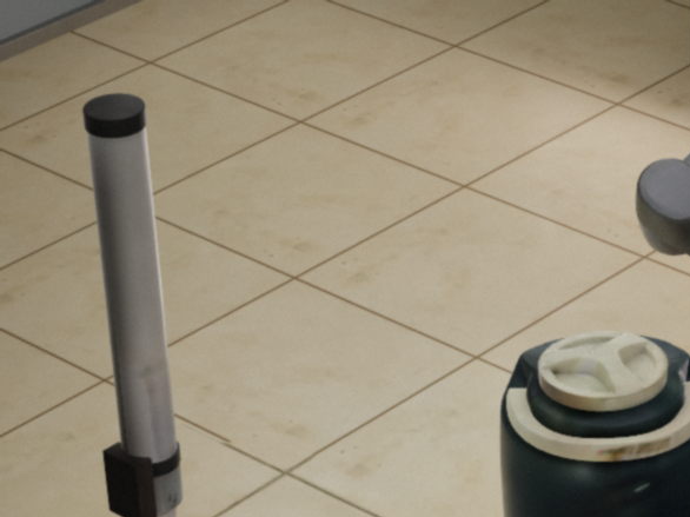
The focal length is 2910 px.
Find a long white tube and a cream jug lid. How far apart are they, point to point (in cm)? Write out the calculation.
Long white tube: at (131, 238), depth ~ 340.7 cm
Cream jug lid: at (605, 379), depth ~ 322.4 cm
Offset in the image plane ~ 58.0 cm
Depth offset = 340.7 - 322.4 = 18.3 cm
Distance = sqrt(offset in the image plane**2 + depth offset**2) = sqrt(58.0**2 + 18.3**2) = 60.8 cm
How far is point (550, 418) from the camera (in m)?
3.219
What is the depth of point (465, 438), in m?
5.348
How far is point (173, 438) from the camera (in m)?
3.577
